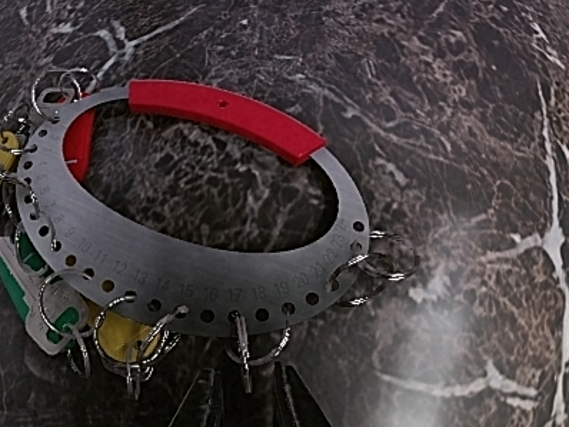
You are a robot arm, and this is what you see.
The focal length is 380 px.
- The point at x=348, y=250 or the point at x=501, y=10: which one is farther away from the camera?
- The point at x=501, y=10 is further.
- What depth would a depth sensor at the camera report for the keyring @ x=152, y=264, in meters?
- Estimated at 0.109 meters.
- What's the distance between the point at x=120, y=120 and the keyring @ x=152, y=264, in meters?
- Around 0.070 meters.
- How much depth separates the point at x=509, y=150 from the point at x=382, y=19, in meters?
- 0.025 meters, approximately.
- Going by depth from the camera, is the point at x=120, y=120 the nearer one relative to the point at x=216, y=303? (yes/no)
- No.
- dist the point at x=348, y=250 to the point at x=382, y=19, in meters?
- 0.135 meters
